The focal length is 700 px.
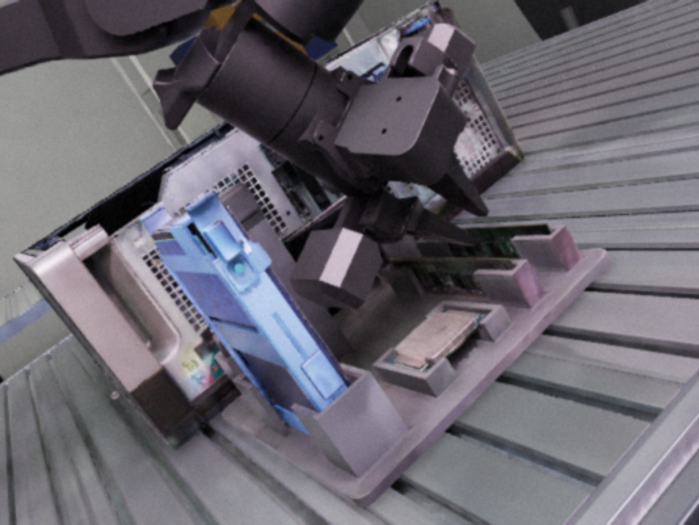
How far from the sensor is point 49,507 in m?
0.570

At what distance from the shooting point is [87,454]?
24.88 inches

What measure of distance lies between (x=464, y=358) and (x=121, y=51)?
0.251 m

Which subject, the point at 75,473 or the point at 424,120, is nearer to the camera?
the point at 424,120

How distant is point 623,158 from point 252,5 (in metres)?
0.330

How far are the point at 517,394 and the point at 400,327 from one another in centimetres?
14.0

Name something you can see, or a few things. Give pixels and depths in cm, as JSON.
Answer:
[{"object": "ram module", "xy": [455, 274], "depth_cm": 45.6}, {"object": "silver processor", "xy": [442, 332], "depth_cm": 40.1}]

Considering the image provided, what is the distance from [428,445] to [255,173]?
293 millimetres

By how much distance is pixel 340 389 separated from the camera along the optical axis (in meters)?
0.355

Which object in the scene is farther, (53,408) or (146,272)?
(53,408)

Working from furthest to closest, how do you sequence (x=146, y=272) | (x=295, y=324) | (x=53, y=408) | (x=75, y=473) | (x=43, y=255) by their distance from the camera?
(x=53, y=408), (x=75, y=473), (x=146, y=272), (x=43, y=255), (x=295, y=324)

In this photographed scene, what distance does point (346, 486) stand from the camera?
13.76 inches

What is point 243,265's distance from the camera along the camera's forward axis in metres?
0.331

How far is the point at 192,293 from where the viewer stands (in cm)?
41.3

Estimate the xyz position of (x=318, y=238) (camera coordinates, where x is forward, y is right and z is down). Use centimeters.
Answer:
(42.3, -1.9, -1.5)

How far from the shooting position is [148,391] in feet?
1.684

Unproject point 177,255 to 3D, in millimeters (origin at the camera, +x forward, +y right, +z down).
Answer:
(377, -93, -4)

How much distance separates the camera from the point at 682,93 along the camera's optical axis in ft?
1.948
